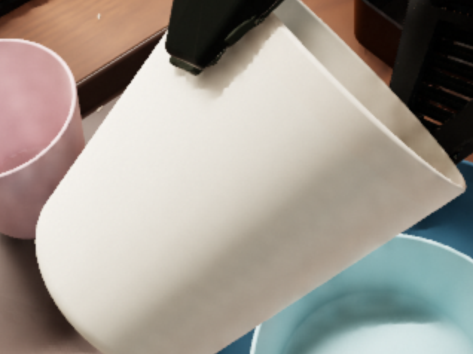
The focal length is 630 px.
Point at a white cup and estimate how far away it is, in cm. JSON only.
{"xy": [238, 152], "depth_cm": 11.8}
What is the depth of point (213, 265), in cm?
12.7
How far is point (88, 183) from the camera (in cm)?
14.0
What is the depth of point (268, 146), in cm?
11.6
